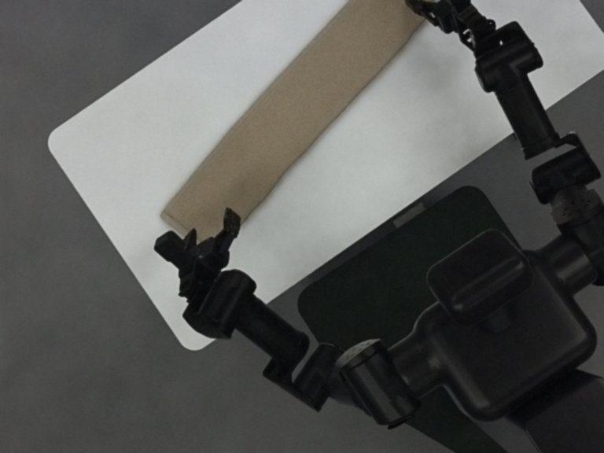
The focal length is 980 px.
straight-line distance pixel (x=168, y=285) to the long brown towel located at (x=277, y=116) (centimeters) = 45
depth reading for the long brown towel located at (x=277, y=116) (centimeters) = 224
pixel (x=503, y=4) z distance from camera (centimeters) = 226
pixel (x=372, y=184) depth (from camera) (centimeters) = 224
